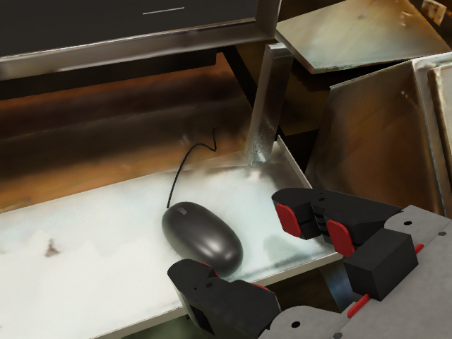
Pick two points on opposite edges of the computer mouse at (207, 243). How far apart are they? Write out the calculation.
True span ~ 10.4 cm
Opposite edges: (165, 211), (239, 267)
Span in the image = sqrt((239 - 165)**2 + (267 - 211)**2) = 93 px
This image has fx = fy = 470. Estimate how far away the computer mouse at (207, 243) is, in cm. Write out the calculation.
Depth = focal length * true span / span in the image = 470 * 10.4 / 93 = 52.6 cm
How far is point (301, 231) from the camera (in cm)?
45.4
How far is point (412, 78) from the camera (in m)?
0.48
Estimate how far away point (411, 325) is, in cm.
26.2
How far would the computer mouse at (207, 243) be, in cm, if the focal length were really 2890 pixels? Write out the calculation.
Depth = focal length * true span / span in the image = 2890 * 10.4 / 93 = 323.2 cm
